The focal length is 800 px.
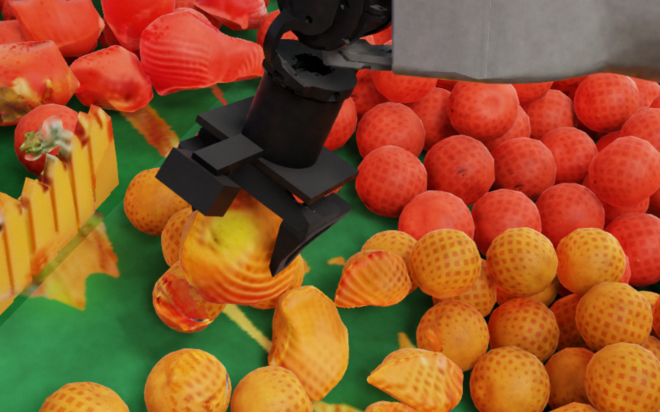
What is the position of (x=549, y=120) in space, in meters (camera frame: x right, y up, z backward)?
(0.290, 0.113, -1.054)

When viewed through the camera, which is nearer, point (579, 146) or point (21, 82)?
point (21, 82)

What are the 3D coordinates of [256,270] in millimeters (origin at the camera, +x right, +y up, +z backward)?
(-53, -47, -584)

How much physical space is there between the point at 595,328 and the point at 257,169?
36.4cm

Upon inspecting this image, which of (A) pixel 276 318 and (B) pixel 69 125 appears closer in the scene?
(A) pixel 276 318

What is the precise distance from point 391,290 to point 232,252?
0.199 m

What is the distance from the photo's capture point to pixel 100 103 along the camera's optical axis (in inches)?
37.94

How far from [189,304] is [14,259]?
0.536 feet

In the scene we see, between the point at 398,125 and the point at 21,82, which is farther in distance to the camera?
the point at 398,125

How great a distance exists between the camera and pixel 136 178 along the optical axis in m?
0.808

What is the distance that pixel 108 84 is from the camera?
37.08 inches

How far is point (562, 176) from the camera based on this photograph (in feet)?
3.273

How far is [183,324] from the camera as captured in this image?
0.710 m

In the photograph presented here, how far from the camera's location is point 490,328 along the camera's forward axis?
0.775 m

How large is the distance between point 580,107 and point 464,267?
41.9cm

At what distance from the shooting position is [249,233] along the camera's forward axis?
1.916 feet

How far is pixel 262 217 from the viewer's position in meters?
0.599

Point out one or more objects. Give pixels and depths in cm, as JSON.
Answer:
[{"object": "yellow picket fence divider", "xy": [68, 192], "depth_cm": 77.9}, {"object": "orange fruit", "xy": [394, 284], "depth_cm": 72.7}, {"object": "red fruit", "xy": [235, 4], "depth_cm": 108.2}]
